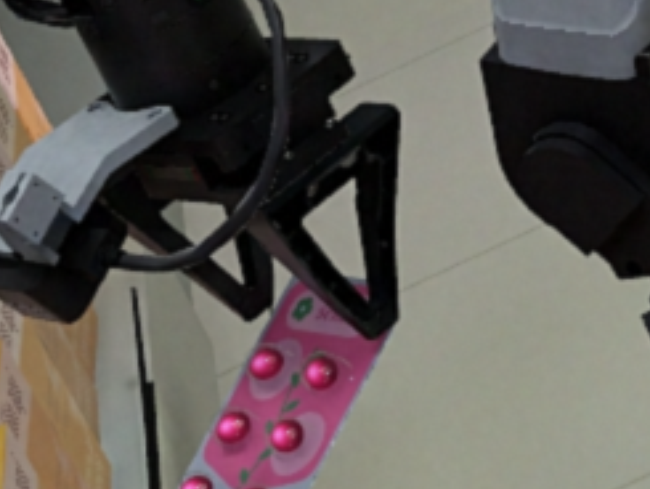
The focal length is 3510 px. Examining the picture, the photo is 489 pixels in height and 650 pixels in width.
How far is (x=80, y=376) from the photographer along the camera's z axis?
2199 millimetres

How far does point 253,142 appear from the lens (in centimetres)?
119.5

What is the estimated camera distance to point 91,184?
1193 mm

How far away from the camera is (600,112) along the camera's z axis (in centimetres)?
110.9

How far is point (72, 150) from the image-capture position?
1.213m

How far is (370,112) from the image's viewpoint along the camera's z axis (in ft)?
4.005

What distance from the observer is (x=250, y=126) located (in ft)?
3.917
